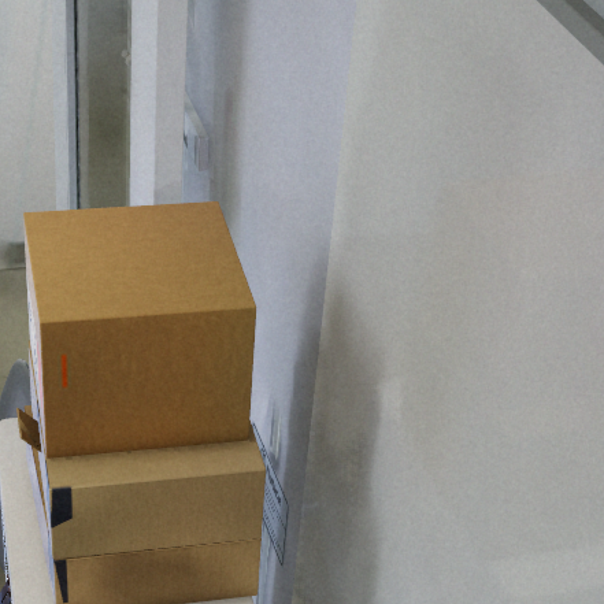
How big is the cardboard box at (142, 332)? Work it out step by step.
Physical size ≈ 30.0 cm
Edge pixels: (135, 205), (150, 449)
Apparent size = sqrt((150 - 135)^2 + (449 - 205)^2) = 244 px
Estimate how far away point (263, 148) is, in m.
2.13
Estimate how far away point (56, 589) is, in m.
1.75
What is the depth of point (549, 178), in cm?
125.2
